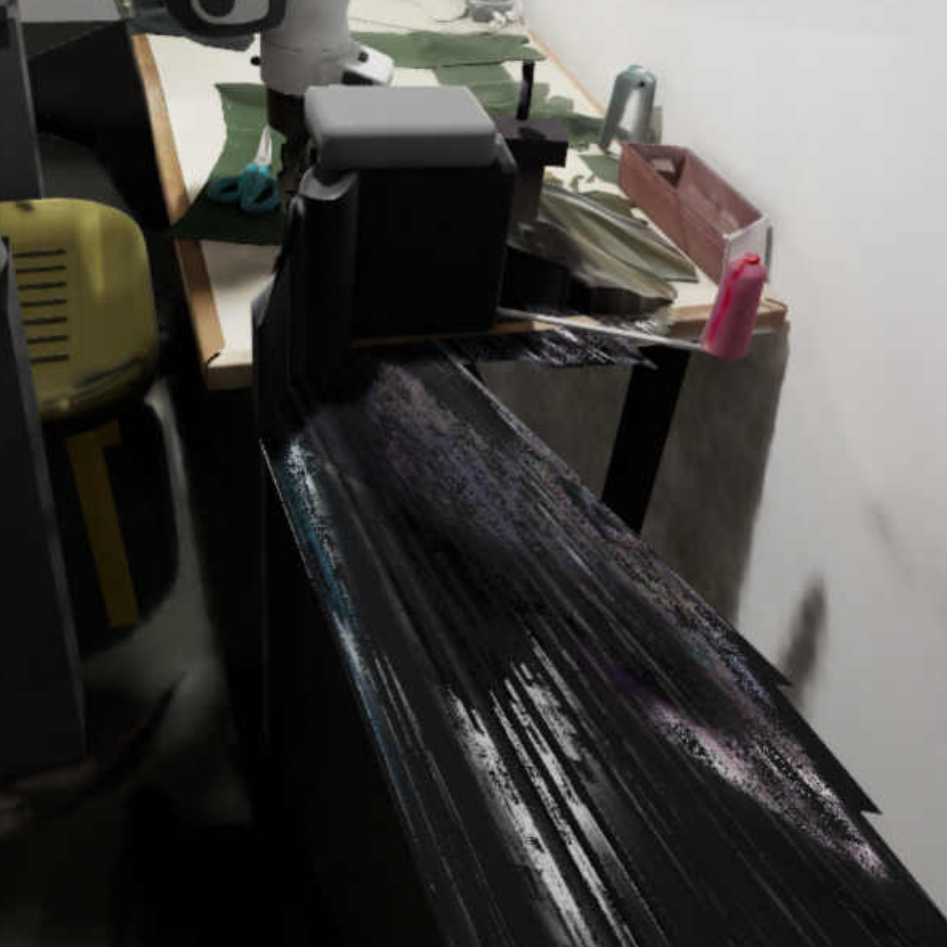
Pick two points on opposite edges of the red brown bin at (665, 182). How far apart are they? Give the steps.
Physical size ≈ 9.5 cm
Edges: (662, 232), (721, 174)
Size in pixels = sqrt((721 - 662)^2 + (232 - 174)^2) = 83 px
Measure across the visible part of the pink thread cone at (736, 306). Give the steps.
Physical size ≈ 10.4 cm
Edges: (719, 359), (754, 254)
Size in pixels = sqrt((754 - 719)^2 + (359 - 254)^2) = 111 px
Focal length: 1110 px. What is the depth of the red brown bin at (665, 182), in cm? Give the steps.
Depth = focal length * physical size / size in pixels = 1110 * 9.5 / 83 = 127.0 cm
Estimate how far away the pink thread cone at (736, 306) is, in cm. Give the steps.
Depth = focal length * physical size / size in pixels = 1110 * 10.4 / 111 = 104.0 cm
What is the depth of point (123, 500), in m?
1.918
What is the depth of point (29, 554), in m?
1.267
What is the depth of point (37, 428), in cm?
128.3
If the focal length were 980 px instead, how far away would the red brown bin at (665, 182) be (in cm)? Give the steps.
Depth = focal length * physical size / size in pixels = 980 * 9.5 / 83 = 112.2 cm
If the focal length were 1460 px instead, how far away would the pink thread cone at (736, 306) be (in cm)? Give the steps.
Depth = focal length * physical size / size in pixels = 1460 * 10.4 / 111 = 136.8 cm
